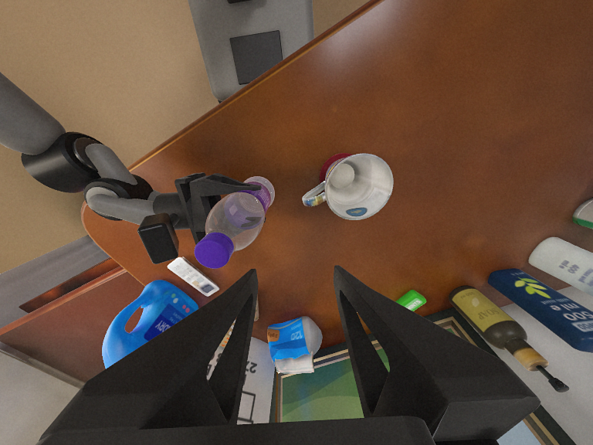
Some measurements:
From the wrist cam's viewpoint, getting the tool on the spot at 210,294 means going down.
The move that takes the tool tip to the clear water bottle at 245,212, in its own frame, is 5.2 centimeters left, 0.6 centimeters up and 8.9 centimeters forward.
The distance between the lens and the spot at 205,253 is 15.1 centimeters.
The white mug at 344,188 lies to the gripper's right.
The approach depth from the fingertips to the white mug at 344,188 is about 25.0 centimeters.
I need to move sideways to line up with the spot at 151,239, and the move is 13.7 centimeters left.
